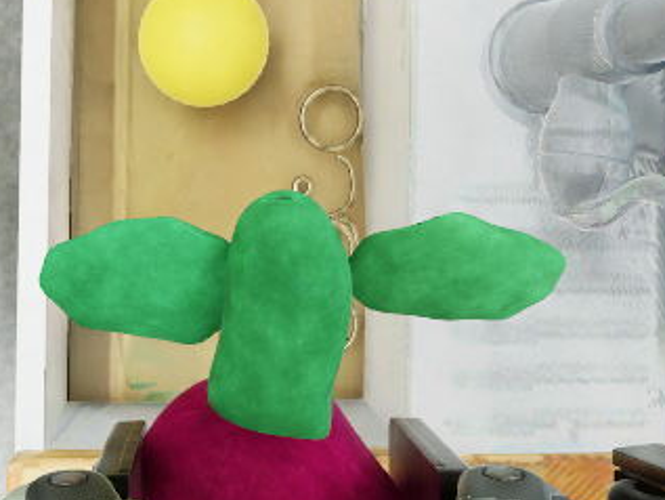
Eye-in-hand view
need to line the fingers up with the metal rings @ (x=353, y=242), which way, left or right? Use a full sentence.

The lateral correction needed for the metal rings @ (x=353, y=242) is to the right.

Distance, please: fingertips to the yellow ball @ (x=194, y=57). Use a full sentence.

From the fingertips, the distance to the yellow ball @ (x=194, y=57) comes to 23.1 cm.

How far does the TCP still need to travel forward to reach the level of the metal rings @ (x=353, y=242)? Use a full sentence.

Projected onto the approach axis, the distance from the fingertips to the metal rings @ (x=353, y=242) comes to 26.2 cm.

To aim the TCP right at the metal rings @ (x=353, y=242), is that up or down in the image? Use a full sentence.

Pointing the TCP at the metal rings @ (x=353, y=242) means moving it in the image up.

